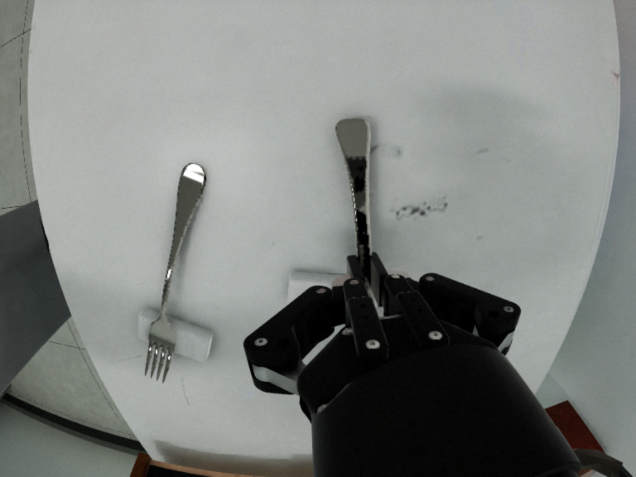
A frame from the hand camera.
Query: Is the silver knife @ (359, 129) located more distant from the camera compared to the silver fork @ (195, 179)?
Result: No
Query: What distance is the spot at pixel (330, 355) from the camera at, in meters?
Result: It's about 0.114 m away.
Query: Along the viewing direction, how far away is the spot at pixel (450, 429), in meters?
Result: Estimated at 0.051 m.
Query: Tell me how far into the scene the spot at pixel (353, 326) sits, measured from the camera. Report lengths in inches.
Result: It's about 4.8 in away.
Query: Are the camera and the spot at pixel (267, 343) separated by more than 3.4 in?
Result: Yes
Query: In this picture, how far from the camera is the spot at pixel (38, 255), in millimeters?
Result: It's roughly 321 mm from the lens.
